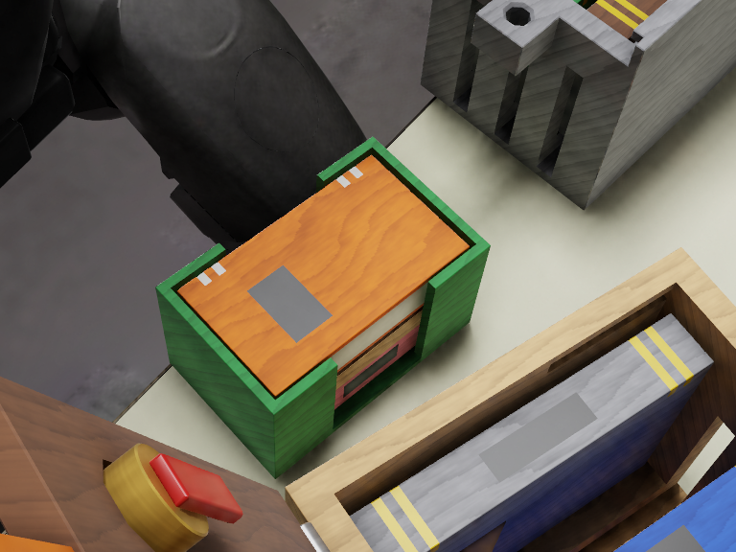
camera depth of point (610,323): 0.28 metres
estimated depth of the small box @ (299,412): 0.33 metres
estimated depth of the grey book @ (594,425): 0.28 metres
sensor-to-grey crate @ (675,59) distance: 0.37 metres
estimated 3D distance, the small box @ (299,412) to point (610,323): 0.09 metres
